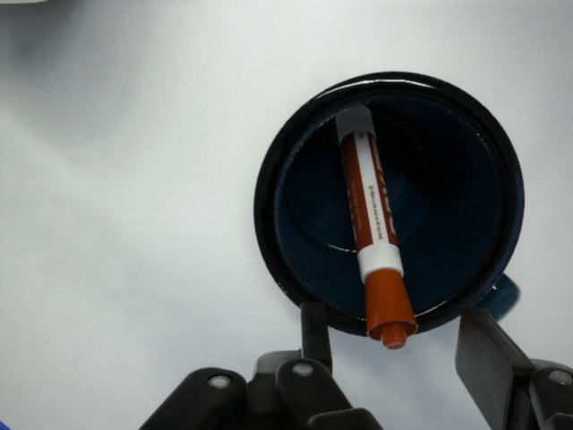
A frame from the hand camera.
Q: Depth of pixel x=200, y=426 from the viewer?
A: roughly 3.9 inches
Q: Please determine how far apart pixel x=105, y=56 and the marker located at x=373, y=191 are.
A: roughly 6.2 inches
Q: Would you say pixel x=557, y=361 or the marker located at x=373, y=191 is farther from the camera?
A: pixel x=557, y=361
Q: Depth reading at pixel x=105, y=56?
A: roughly 11.0 inches
